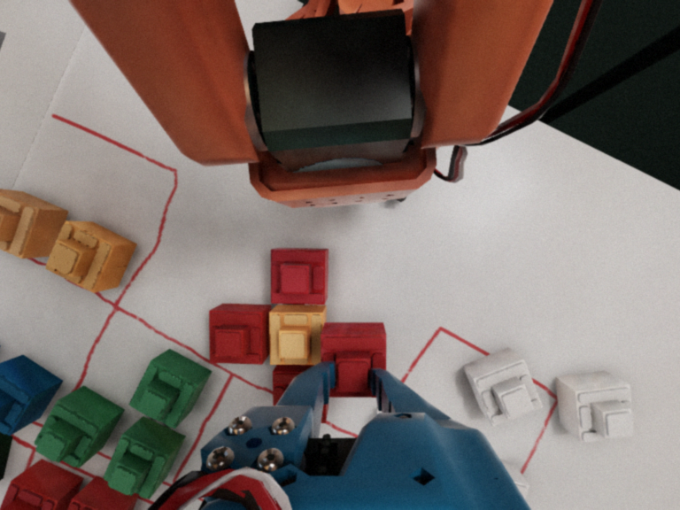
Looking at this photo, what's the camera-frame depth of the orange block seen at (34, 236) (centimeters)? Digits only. 19.8
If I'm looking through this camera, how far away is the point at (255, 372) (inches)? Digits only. 8.4
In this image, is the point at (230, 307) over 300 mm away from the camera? No.
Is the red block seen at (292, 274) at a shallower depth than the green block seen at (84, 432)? Yes.
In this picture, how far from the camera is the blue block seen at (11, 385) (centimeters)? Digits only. 20.2
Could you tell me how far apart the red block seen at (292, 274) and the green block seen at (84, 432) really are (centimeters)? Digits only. 16.6
